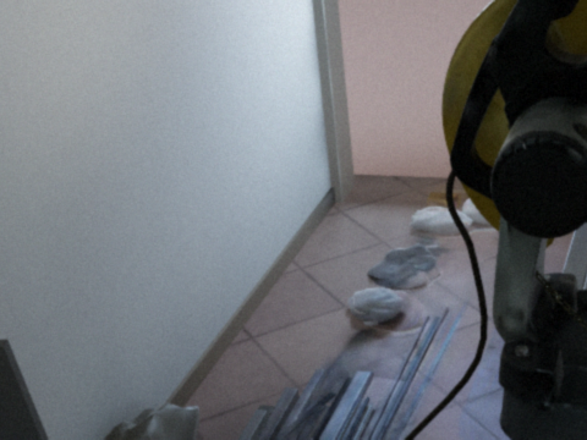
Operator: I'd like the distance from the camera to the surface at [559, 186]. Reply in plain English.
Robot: As far as I can tell, the surface at [559, 186] is 104.5 cm from the camera.
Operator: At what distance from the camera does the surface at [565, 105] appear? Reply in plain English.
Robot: From the lens, the surface at [565, 105] is about 110.2 cm away.
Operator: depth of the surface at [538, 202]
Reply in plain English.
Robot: Measured from the camera, the surface at [538, 202] is 105.9 cm away.
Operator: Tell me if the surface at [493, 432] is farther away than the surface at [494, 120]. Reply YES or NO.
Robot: YES
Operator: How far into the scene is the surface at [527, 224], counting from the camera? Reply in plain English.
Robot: The image puts the surface at [527, 224] at a depth of 107.4 cm.
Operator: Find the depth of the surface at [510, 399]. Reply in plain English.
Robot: The range from the camera to the surface at [510, 399] is 120.0 cm.
